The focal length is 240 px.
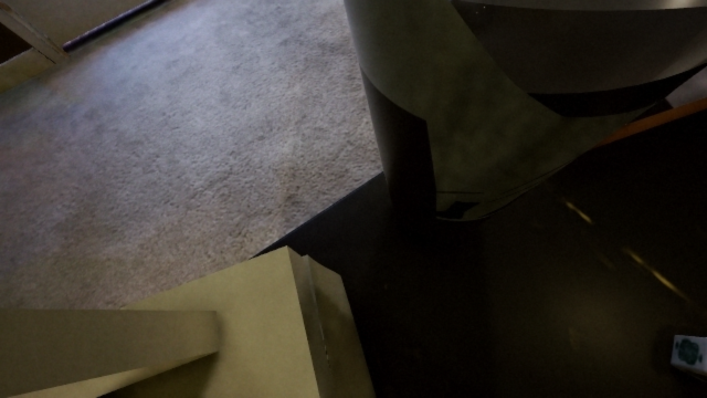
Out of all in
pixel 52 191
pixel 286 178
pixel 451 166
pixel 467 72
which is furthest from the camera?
pixel 52 191

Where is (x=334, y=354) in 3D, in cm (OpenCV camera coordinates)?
(-0.7, 5.9, 9.3)

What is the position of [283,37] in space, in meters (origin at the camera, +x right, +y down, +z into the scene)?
(-0.275, -0.634, 0.956)

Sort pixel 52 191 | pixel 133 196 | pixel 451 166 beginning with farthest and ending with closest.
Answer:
pixel 52 191
pixel 133 196
pixel 451 166

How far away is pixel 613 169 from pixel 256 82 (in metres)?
0.959

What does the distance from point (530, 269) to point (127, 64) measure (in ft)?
5.058

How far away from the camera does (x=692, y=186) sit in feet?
0.493

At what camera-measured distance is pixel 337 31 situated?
91.7 centimetres

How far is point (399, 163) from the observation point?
82mm

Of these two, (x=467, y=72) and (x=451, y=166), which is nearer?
(x=467, y=72)

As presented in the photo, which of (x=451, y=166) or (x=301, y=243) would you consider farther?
(x=301, y=243)

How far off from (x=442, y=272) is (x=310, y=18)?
1.153 meters

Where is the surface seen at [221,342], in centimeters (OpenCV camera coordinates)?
(-4.0, 4.4, 7.5)

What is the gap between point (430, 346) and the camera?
0.138m

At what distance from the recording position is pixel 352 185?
63.8cm

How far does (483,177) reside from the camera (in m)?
0.065

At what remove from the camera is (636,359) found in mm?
122

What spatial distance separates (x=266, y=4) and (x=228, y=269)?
1365mm

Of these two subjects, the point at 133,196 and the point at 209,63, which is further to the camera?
the point at 209,63

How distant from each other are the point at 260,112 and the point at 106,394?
2.752 feet

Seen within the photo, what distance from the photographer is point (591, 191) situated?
0.158 m

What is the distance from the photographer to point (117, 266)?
646 mm

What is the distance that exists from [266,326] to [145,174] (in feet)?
3.096
